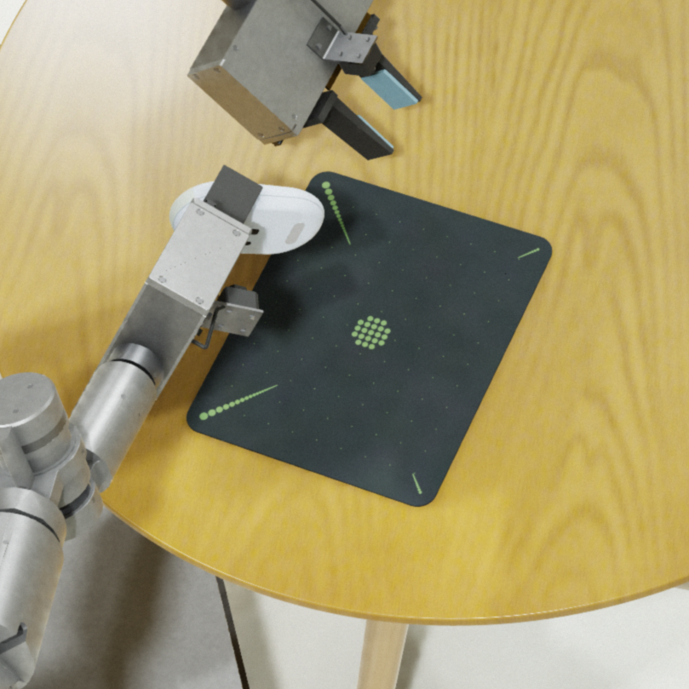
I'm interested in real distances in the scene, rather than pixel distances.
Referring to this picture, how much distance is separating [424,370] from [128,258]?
10.22 inches

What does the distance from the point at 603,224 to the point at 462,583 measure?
0.324 m

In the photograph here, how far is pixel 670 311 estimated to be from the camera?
2326mm

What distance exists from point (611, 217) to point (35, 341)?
45.3cm

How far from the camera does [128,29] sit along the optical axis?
252.6 cm

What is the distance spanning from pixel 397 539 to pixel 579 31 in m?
0.475

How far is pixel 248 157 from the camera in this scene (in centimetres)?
244.5

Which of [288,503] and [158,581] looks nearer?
[288,503]

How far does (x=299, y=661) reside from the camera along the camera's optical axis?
304.6 cm

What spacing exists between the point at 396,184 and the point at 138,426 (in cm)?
53.6

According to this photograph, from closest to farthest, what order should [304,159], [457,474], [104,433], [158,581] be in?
[104,433] → [457,474] → [304,159] → [158,581]

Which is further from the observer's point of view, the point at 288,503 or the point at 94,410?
the point at 288,503

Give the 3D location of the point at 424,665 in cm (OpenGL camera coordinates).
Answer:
(7.8, -31.5, -302.8)

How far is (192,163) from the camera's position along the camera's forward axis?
2448 mm

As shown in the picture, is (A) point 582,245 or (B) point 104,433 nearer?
(B) point 104,433

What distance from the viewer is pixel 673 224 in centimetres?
236.6

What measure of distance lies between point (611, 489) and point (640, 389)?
0.284ft

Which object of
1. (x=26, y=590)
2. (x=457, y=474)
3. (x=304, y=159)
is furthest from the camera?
(x=304, y=159)

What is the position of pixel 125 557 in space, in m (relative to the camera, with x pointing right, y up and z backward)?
(-0.188, -0.183, -2.660)

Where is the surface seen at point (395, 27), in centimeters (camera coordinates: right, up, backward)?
(4.1, 25.6, -249.5)

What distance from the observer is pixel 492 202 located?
2396 millimetres

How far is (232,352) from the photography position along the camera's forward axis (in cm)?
234.9

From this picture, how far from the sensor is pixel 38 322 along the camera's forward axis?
2.386 metres
